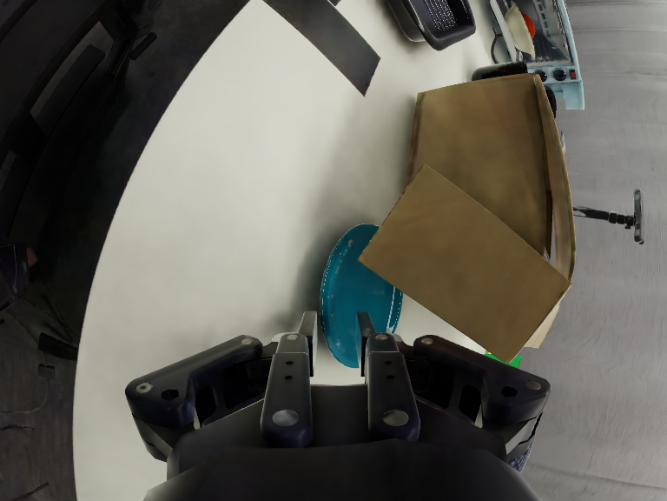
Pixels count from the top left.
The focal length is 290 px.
Query: Which of these two is further from the camera: the brown cardboard box seen at x=498, y=156, the cream dish seen at x=518, y=32? Answer in JSON.
Result: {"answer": "cream dish"}
Query: Range to the spot at x=256, y=353 (metres)? Answer in JSON.
Result: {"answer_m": 0.105}
Query: Tell me how far into the scene the spot at x=487, y=319 sits, measured from the camera. Give it in metres. Answer in JSON.
Result: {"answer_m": 0.136}
Query: Could you tell me how far apart the cream dish seen at x=518, y=32 and the brown cardboard box seen at x=498, y=156 really are (metres)? Answer in JSON.
Result: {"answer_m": 0.574}
Query: How far is the spot at x=129, y=116 from where the picture was taken (metres)? Answer in JSON.
Result: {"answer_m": 0.634}
Query: What's the range from the camera to the spot at x=527, y=188 (metres)? Answer in JSON.
Result: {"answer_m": 0.152}
Query: Tell me how far into the scene the spot at x=41, y=187 sits, measured from the camera. Give it in metres. Answer in JSON.
Result: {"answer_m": 0.479}
Query: Depth of the spot at x=599, y=334 from the viewer (metres)? Answer in JSON.
Result: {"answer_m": 0.674}
